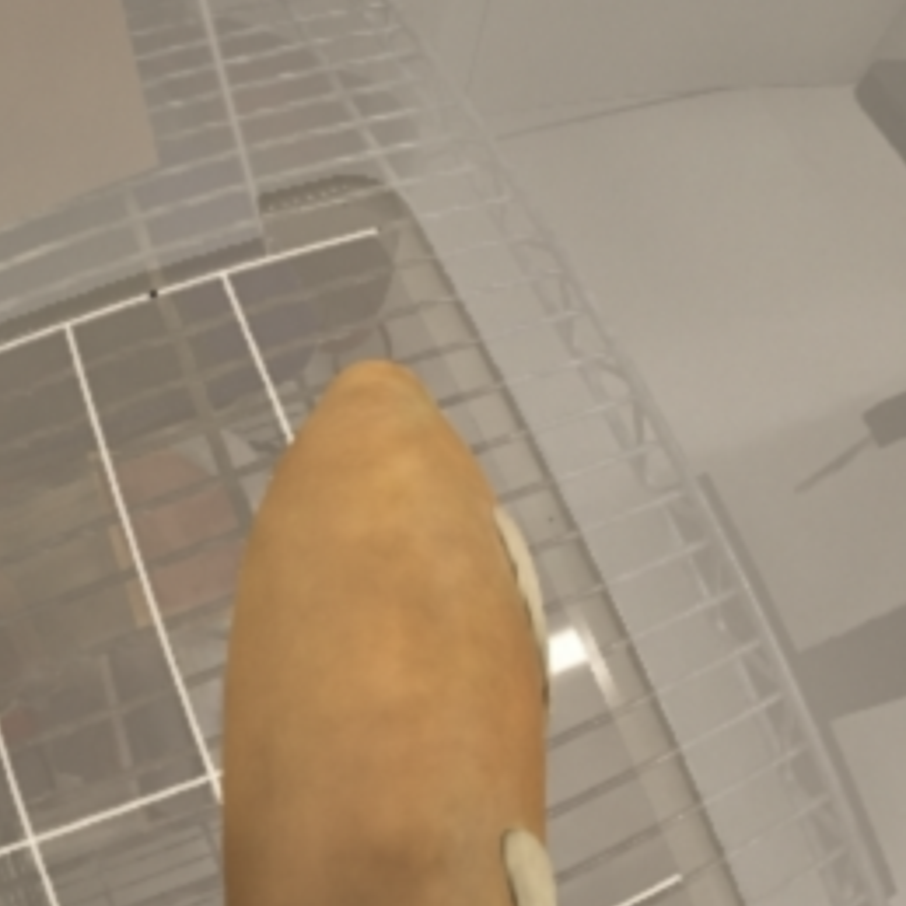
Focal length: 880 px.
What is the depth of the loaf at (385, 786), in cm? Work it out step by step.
Real size ≈ 4.6 cm
Edge pixels: (221, 789), (545, 784)
Size in pixels = √((545 - 221)² + (789 - 784)²) = 324 px
Depth = focal length × real size / size in pixels = 880 × 4.6 / 324 = 12.5 cm
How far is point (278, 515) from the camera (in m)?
0.126
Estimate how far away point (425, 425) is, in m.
0.134
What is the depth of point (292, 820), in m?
0.108
